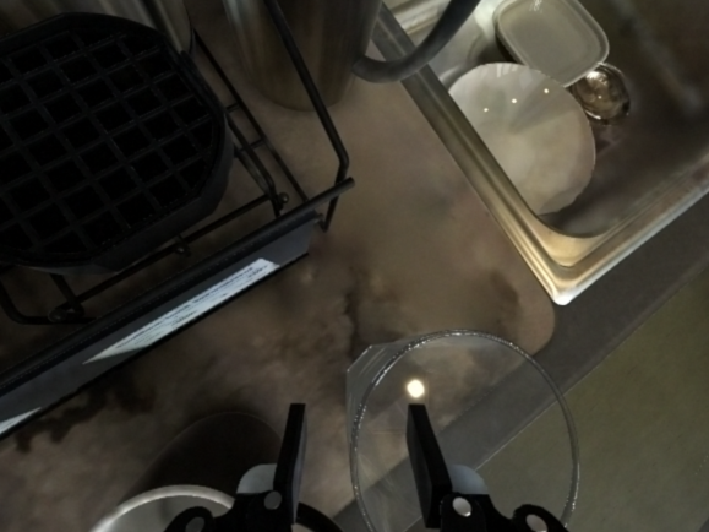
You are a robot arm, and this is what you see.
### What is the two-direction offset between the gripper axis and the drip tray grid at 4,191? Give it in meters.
Left 0.137 metres, up 0.097 metres

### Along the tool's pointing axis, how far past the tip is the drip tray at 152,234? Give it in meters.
0.015 metres

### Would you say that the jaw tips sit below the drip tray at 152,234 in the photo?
Yes

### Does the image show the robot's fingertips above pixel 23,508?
Yes

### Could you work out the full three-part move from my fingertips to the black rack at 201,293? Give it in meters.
Left 0.075 metres, up 0.047 metres, forward 0.028 metres

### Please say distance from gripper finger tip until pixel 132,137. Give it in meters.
0.164 metres

